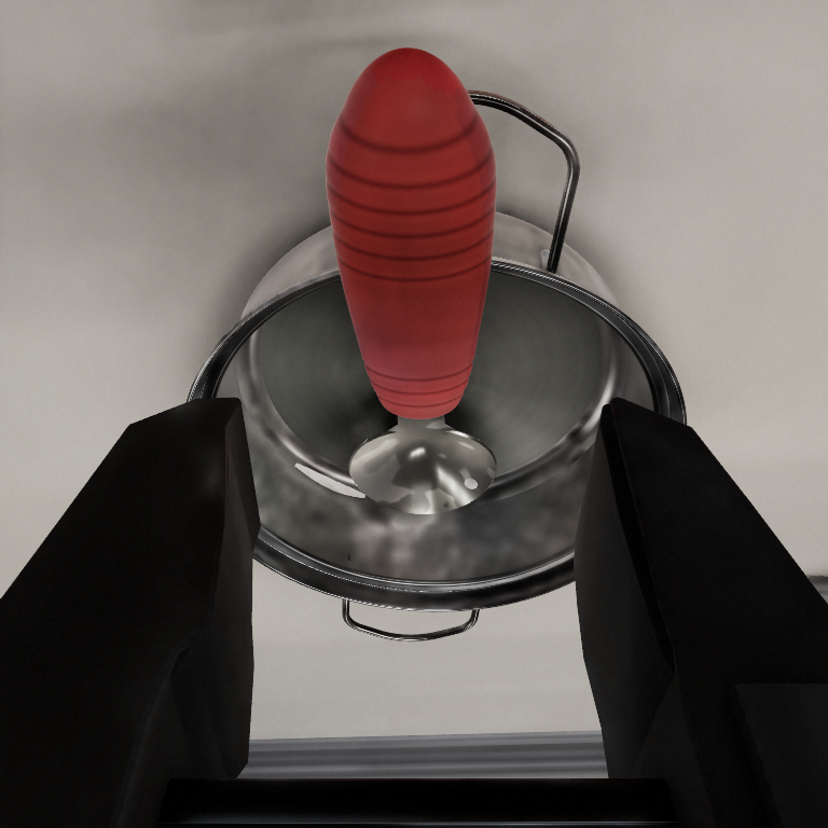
Prompt: Fingertips to the red handled utensil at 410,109, what's the distance? [cm] Digits only.
Response: 3.9

Prompt: Tell me how far the end effector's fingertips are from the point at 678,205. [cm] Digits only.
Response: 9.2

Prompt: The point at 535,65 — left of the gripper or not?
Response: No

